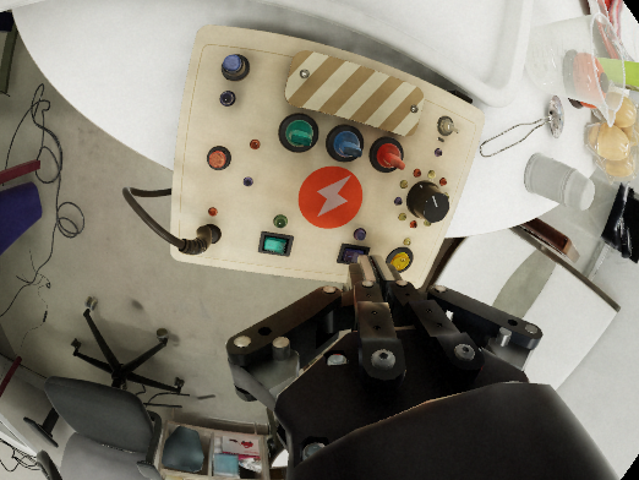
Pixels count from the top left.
1. How far back from the lens is the wooden busy board at (267, 185), in centimeters?
15.5 centimeters
2. camera to the black cable plug at (200, 244) distance pls
Measure in centimeters.
13.4 centimeters
3. Range to pixel (486, 99), in centimeters?
14.8 centimeters
